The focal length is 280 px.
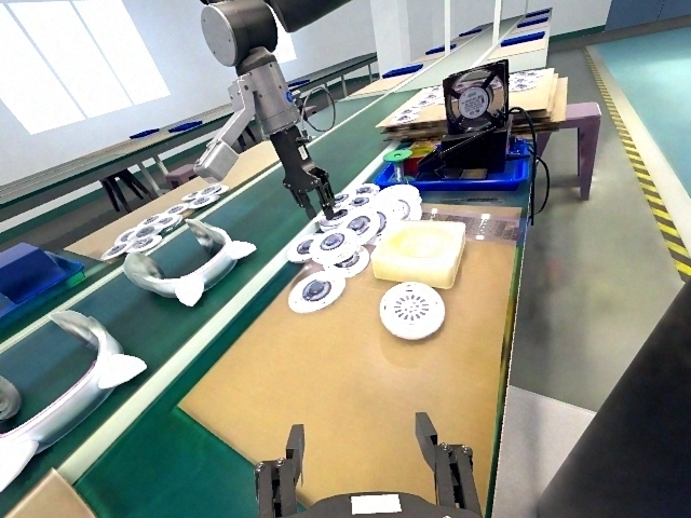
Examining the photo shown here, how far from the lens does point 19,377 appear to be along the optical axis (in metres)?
0.47

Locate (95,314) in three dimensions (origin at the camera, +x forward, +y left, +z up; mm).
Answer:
(563, 502, -112)

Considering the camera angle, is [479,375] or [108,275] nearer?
[479,375]

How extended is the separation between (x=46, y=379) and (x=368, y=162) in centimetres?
87.0

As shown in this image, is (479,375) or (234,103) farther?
(234,103)

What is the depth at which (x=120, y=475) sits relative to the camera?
0.991 ft

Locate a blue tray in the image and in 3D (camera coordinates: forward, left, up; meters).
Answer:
(518,171), at (0.616, -0.381, 0.193)

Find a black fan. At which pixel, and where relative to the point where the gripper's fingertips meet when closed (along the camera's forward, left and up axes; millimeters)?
(485,90), offset (388, -273, 449)

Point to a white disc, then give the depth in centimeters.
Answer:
[419,310], 36.7 centimeters

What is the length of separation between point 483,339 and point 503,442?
1.493ft

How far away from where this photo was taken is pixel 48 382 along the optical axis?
0.44 meters

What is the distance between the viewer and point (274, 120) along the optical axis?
1.261 feet

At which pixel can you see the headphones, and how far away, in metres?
[92,335], 0.444 metres

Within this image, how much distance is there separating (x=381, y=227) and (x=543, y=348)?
904mm

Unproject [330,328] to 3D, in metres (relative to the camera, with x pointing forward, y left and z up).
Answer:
(0.391, 0.020, -0.097)

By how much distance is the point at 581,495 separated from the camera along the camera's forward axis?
34.5 centimetres

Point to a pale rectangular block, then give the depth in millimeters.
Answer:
(435, 246), 448 millimeters

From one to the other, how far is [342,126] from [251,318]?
1193mm

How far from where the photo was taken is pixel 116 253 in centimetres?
74.3

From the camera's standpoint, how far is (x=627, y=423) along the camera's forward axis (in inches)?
9.82

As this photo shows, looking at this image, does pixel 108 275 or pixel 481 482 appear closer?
pixel 481 482

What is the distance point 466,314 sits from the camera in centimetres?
35.9
